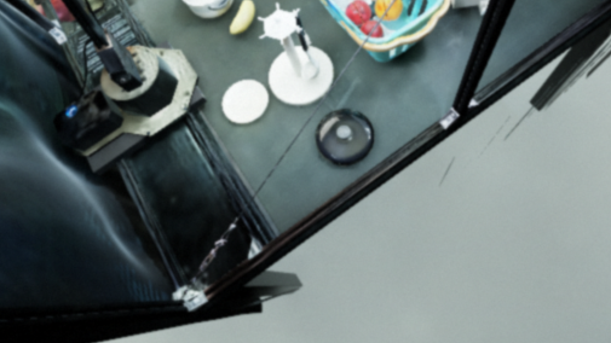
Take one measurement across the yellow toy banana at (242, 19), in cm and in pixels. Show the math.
Physical size ≈ 8.7 cm
Opposite edges: (235, 34), (252, 1)
Size in pixels = sqrt((252 - 235)^2 + (34 - 1)^2) = 37 px
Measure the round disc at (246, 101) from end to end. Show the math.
Physical size ≈ 9.7 cm
Opposite edges: (222, 101), (267, 101)
Size in pixels = 267 - 222 = 45 px
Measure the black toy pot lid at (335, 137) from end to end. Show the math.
Physical size ≈ 11.7 cm
Opposite edges: (314, 137), (375, 137)
Size in pixels = 375 - 314 = 61 px
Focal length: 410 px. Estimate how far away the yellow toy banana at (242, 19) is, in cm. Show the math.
Distance from the camera = focal length * physical size / size in pixels = 410 * 8.7 / 37 = 96.4 cm
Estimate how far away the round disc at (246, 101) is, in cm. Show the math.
Distance from the camera = focal length * physical size / size in pixels = 410 * 9.7 / 45 = 88.4 cm
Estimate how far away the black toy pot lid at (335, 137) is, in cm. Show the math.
Distance from the camera = focal length * physical size / size in pixels = 410 * 11.7 / 61 = 78.6 cm
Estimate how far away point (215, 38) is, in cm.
95.1
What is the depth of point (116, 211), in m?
0.835
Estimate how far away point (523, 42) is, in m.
0.815
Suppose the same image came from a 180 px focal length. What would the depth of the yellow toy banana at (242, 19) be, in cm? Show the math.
Distance from the camera = focal length * physical size / size in pixels = 180 * 8.7 / 37 = 42.3 cm
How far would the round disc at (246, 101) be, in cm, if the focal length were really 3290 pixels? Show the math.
Distance from the camera = focal length * physical size / size in pixels = 3290 * 9.7 / 45 = 709.2 cm
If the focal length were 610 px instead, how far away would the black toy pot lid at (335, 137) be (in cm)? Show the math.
Distance from the camera = focal length * physical size / size in pixels = 610 * 11.7 / 61 = 117.0 cm
